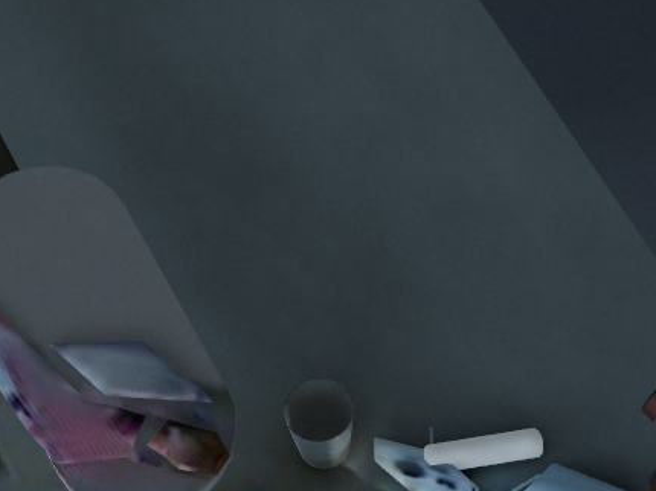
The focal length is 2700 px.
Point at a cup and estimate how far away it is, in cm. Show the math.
Position in the image: (316, 410)
Opposite edges: (286, 423), (352, 423)
Apparent span = 352 - 286 = 66 px
Real span ~ 7.4 cm
Depth = focal length * real span / apparent span = 2700 * 7.4 / 66 = 302.7 cm
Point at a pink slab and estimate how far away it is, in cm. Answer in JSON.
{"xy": [84, 436], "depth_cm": 284.3}
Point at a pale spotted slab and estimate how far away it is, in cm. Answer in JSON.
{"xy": [447, 487], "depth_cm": 291.0}
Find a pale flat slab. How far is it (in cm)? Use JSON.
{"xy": [138, 380], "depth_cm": 286.6}
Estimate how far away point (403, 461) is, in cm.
293.1
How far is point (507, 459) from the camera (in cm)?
292.7
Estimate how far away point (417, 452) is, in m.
2.935
